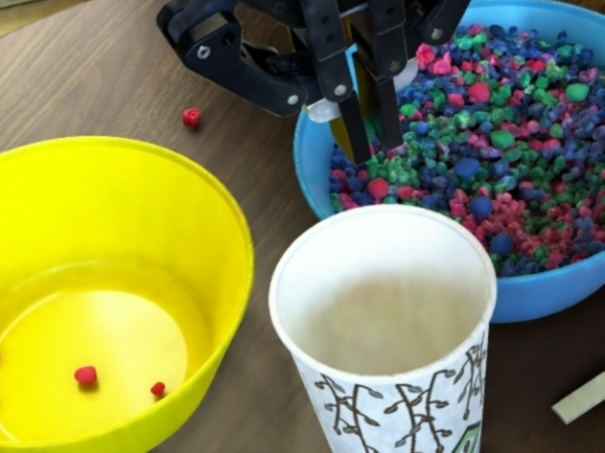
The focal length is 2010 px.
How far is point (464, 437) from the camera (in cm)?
80.1
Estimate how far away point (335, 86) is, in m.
0.73
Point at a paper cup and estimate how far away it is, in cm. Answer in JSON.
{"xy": [421, 342], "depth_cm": 84.7}
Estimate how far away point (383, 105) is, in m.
0.74
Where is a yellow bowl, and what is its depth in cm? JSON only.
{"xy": [67, 269], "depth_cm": 95.7}
